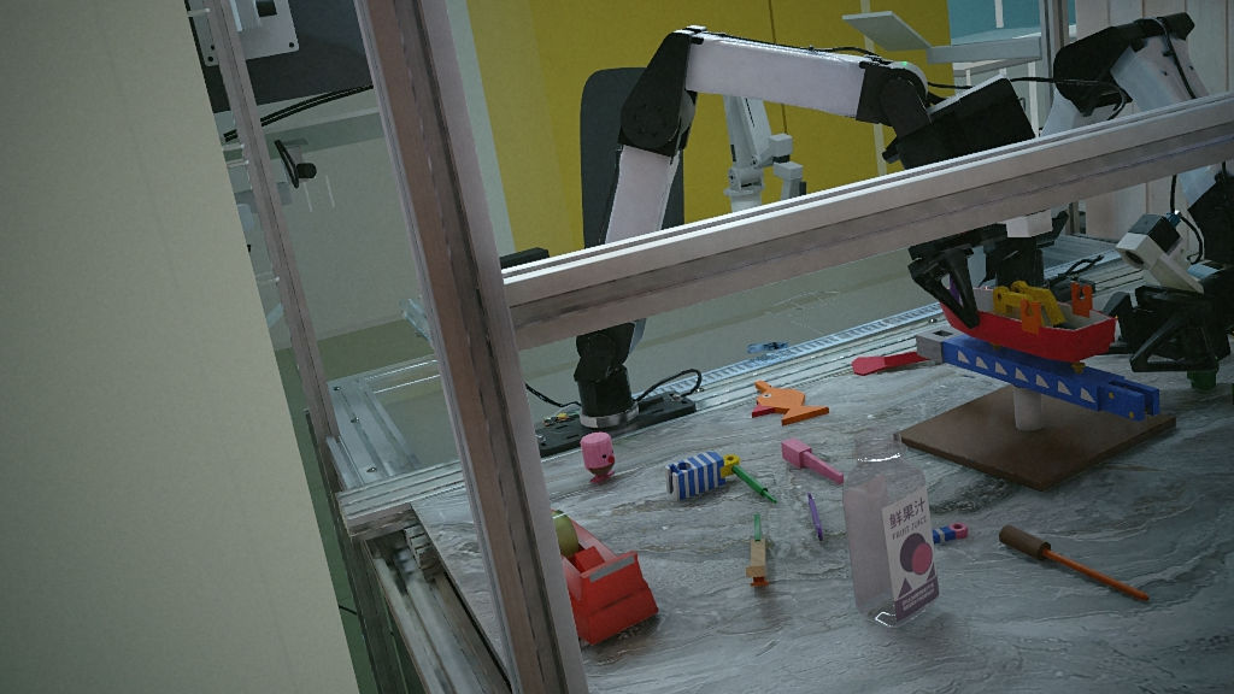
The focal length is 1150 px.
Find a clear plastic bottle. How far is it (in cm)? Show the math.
Location: (881, 553)
Edge pixels: (875, 425), (901, 626)
Size in pixels = √((901 - 875)² + (626 - 425)²) = 203 px
True size ≈ 15.1 cm
Distance from the camera = focal length × true size / size in pixels = 1150 × 15.1 / 203 = 85.5 cm
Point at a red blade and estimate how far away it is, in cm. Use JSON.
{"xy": [858, 363], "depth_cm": 141.8}
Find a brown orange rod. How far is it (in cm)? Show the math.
Location: (1029, 548)
Edge pixels: (1000, 531), (1147, 599)
Size in pixels = √((1147 - 1000)² + (599 - 531)²) = 162 px
True size ≈ 13.0 cm
Distance from the camera = focal length × true size / size in pixels = 1150 × 13.0 / 162 = 92.3 cm
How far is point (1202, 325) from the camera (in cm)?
109.9
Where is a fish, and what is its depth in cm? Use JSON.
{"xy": [770, 394], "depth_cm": 137.4}
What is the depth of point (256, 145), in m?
1.414
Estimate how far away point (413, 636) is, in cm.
107.4
